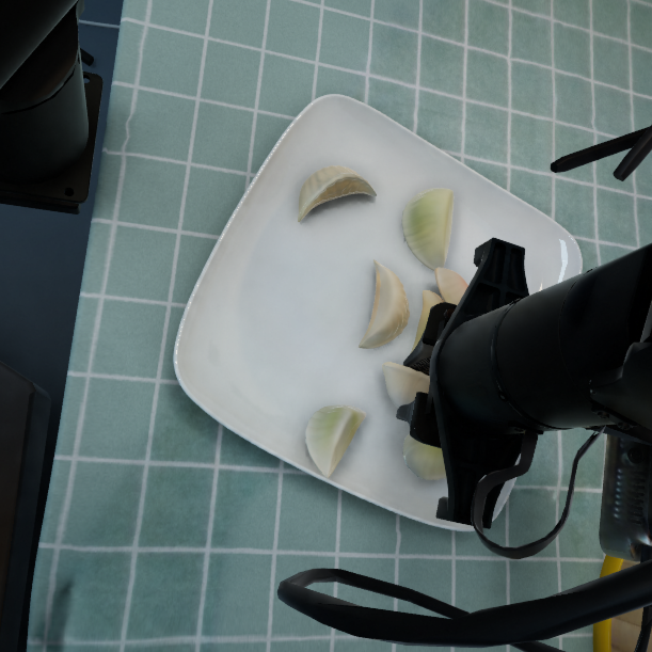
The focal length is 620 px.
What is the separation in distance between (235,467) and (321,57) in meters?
0.289

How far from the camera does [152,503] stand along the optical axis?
0.353 meters

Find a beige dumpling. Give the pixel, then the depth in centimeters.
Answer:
(390, 328), 38.9 centimeters

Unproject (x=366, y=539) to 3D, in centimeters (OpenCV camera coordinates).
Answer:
(2.5, 13.2, 38.6)

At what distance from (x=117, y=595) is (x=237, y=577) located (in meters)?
0.066

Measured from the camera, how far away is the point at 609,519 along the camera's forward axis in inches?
11.45

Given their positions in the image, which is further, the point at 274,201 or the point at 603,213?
the point at 603,213

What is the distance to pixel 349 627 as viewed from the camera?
93mm

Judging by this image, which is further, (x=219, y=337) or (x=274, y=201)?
(x=274, y=201)

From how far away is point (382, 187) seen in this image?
1.410ft

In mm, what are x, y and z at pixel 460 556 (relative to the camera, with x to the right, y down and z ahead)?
(87, 149, 402)

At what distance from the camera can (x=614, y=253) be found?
486 mm

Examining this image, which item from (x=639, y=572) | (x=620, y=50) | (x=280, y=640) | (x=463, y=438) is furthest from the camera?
(x=620, y=50)

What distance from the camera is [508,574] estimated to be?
410 mm

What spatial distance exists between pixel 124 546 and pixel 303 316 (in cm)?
16.9

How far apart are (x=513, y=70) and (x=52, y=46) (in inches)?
14.04

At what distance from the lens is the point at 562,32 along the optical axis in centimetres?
51.5

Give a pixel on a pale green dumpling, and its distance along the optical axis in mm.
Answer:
(345,423), 364 mm

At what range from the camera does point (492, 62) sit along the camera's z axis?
48.7 centimetres
